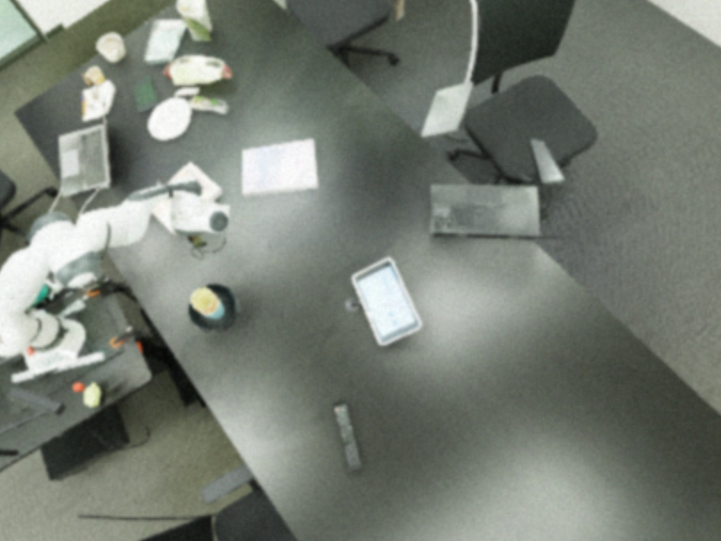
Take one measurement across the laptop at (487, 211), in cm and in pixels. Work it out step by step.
True size ≈ 37.3 cm
Endpoints: (431, 209), (539, 213)
Apparent size = √((539 − 431)² + (213 − 209)²) = 108 px
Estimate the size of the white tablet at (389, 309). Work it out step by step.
True size ≈ 26.4 cm
Endpoints: (370, 266), (402, 336)
Apparent size = √((402 − 370)² + (336 − 266)²) = 77 px
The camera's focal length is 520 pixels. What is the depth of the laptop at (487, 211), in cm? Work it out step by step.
Depth = focal length × true size / apparent size = 520 × 37.3 / 108 = 179.6 cm
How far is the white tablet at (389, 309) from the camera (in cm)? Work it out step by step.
Depth = focal length × true size / apparent size = 520 × 26.4 / 77 = 178.3 cm
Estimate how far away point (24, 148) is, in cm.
318.6
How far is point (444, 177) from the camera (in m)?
1.947
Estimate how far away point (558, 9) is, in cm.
203.2
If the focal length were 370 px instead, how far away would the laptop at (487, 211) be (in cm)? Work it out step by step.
Depth = focal length × true size / apparent size = 370 × 37.3 / 108 = 127.8 cm
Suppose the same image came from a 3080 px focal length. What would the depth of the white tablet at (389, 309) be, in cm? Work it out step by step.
Depth = focal length × true size / apparent size = 3080 × 26.4 / 77 = 1056.0 cm
